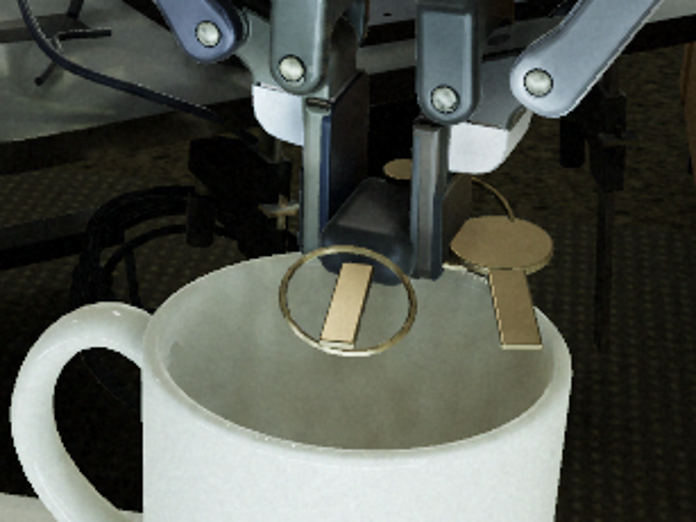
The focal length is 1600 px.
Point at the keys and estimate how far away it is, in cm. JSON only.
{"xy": [379, 234], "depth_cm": 32.9}
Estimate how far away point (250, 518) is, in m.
0.315
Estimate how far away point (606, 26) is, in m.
0.286
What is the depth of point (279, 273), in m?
0.379
